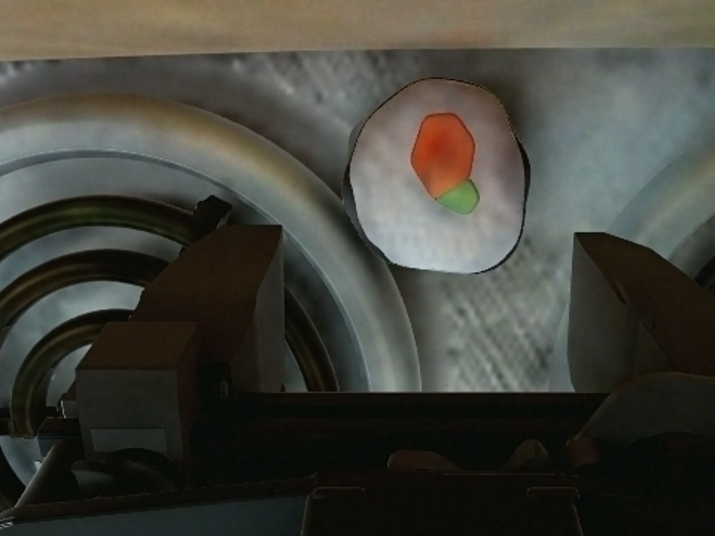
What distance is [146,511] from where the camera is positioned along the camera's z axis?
9.1 cm

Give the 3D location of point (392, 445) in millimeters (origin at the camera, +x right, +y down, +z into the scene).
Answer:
(4, 22, 108)

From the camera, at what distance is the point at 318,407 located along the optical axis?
114 mm

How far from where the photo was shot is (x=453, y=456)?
10.8cm

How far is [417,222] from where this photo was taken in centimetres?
16.0

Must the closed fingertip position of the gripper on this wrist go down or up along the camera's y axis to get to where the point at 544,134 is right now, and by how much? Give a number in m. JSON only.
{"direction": "up", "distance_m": 0.034}

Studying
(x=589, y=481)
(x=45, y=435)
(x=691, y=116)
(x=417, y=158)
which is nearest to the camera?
(x=589, y=481)

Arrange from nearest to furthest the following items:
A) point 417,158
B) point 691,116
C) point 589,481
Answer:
point 589,481 → point 417,158 → point 691,116

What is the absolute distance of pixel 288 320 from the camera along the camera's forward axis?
6.86 inches

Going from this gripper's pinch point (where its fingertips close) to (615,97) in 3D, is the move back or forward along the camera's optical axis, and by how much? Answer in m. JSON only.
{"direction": "forward", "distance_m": 0.028}

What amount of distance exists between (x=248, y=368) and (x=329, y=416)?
0.013 meters

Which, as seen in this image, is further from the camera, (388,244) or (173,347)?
(388,244)

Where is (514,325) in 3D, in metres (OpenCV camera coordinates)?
(0.035, 0.013, 0.191)

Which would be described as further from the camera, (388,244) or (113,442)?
(388,244)

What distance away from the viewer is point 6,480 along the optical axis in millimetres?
188

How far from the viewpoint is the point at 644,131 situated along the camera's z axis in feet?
0.591

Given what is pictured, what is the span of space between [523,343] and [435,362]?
2.0 cm

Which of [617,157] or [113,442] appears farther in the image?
[617,157]

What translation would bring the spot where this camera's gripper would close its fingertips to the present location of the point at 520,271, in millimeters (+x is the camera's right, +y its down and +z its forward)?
(24, -5, 37)

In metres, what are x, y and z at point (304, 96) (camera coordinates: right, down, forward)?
(-0.011, -0.036, 0.183)

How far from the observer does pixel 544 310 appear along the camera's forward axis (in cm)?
19.0

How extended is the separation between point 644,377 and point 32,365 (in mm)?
130

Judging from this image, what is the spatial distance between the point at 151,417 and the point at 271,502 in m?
0.022

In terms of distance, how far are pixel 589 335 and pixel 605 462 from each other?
46mm

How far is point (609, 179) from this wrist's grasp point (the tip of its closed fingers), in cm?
5.8

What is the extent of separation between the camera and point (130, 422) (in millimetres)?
104

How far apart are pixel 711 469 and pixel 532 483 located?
28 mm
